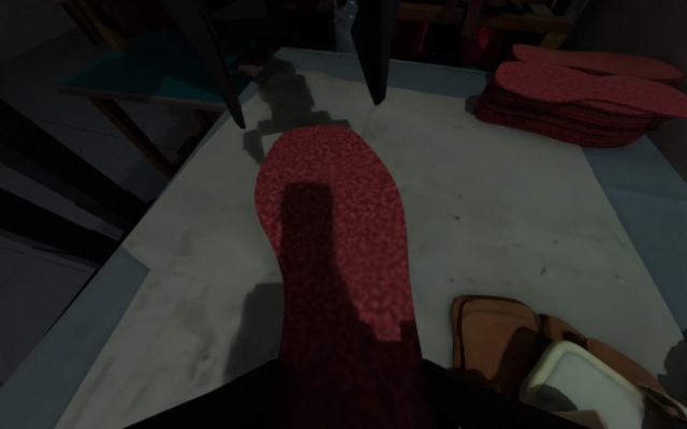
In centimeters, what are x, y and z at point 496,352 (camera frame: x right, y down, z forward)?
(12.7, 11.4, 17.7)

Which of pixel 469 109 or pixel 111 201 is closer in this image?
pixel 469 109

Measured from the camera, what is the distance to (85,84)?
24.60 inches

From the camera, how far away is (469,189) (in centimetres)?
27.9

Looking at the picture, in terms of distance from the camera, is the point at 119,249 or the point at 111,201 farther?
the point at 111,201

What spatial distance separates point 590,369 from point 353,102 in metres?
0.408

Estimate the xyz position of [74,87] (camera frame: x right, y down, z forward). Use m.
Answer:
(-0.780, -0.369, 0.620)

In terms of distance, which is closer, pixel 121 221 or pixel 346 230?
pixel 346 230

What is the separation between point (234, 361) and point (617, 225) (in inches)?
17.30

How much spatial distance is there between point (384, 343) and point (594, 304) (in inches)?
10.41

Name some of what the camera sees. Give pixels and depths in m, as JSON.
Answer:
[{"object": "insole", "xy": [601, 106], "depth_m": 0.283}]

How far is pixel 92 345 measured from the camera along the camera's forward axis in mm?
179

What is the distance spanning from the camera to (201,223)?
9.47 inches

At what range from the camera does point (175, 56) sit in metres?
0.730

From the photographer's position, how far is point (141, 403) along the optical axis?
159mm

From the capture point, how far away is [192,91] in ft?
2.040

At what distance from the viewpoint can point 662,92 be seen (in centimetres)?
28.7

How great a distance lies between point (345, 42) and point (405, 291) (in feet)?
1.916
